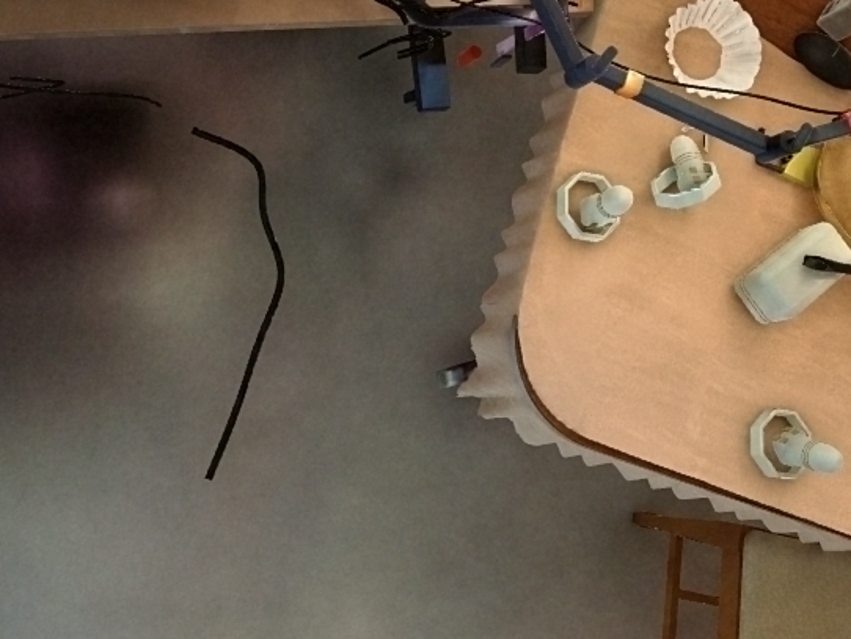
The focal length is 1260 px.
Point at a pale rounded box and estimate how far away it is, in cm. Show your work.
Pixel: (803, 262)
Edges: (741, 298), (849, 249)
Size in pixels = sqrt((849 - 741)^2 + (298 - 249)^2) = 119 px
Real size ≈ 15.5 cm
Distance = focal length * real size / size in pixels = 1260 * 15.5 / 119 = 164.1 cm
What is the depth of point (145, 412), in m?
2.232
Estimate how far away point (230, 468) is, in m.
2.251
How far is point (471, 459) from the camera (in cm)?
236.8
